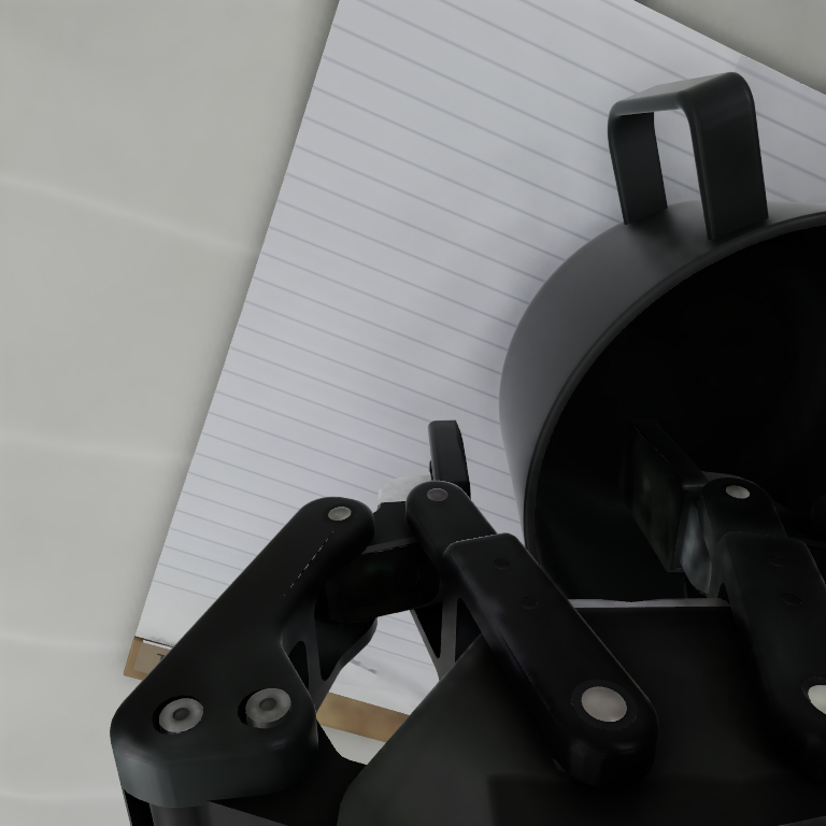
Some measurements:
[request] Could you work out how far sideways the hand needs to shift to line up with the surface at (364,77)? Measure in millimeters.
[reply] Left 47 mm
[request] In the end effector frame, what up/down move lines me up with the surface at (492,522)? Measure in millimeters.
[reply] Down 59 mm
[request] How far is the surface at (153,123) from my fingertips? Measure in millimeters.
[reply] 152 mm
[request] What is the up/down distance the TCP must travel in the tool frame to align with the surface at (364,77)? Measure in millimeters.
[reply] Up 93 mm
